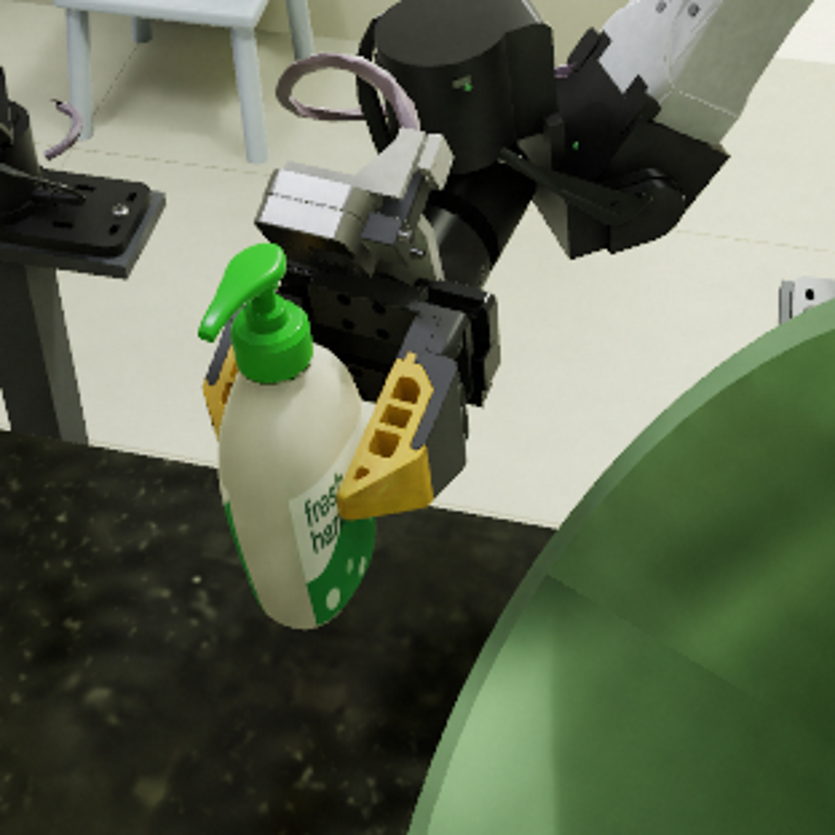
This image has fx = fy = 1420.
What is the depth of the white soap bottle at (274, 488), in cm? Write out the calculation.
Actual size: about 4.6 cm
Opposite edges: (222, 493), (342, 483)
Size in the image = sqrt((342 - 222)^2 + (493 - 483)^2) = 120 px
Distance from the camera = focal length * actual size / size in the image = 1420 * 4.6 / 120 = 54.4 cm
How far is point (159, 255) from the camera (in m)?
2.096
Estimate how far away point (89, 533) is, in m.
0.785
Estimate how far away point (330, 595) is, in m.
0.573
